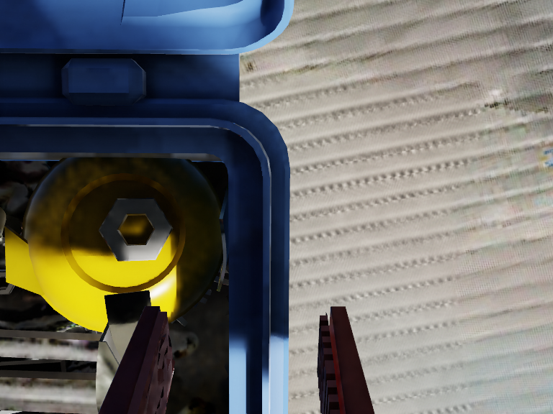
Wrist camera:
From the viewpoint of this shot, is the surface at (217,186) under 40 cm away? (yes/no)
yes

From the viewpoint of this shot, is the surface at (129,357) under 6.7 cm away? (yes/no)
no

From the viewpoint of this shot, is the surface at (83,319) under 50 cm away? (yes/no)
yes

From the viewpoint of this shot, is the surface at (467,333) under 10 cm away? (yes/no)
no

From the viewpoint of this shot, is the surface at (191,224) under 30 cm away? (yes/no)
yes

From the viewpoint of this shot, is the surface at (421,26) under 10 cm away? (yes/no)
no

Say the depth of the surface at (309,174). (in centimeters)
26.2 cm

